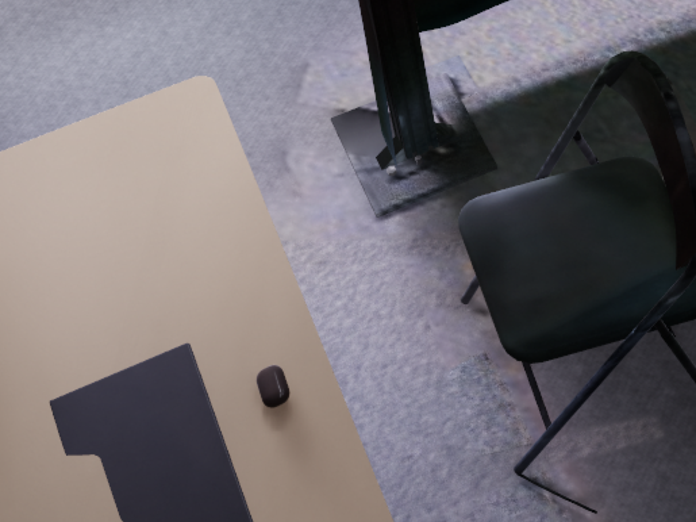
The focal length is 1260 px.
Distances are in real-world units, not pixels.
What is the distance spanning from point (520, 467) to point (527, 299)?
449 millimetres

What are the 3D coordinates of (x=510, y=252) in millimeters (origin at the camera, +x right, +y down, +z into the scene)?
(297, -16, 2291)

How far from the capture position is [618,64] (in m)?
2.136

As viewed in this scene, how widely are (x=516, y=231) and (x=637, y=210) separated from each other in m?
0.225

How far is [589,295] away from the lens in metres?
2.222

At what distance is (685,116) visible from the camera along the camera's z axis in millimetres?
1998

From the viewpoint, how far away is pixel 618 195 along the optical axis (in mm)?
2310

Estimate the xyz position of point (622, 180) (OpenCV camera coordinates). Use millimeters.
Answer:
(512, -149, 2324)

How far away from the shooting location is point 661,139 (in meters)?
2.085

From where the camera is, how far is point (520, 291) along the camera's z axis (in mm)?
2249

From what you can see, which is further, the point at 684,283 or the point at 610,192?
the point at 610,192

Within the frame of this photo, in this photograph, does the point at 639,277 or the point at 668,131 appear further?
the point at 639,277

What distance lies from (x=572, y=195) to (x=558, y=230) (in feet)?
0.261

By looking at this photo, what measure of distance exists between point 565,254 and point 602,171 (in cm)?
19.2

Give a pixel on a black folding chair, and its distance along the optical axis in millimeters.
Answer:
[546, 253], 2277 millimeters

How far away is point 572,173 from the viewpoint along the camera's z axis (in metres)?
2.349

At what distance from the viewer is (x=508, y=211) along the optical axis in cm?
233.3

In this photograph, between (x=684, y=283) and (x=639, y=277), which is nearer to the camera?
(x=684, y=283)
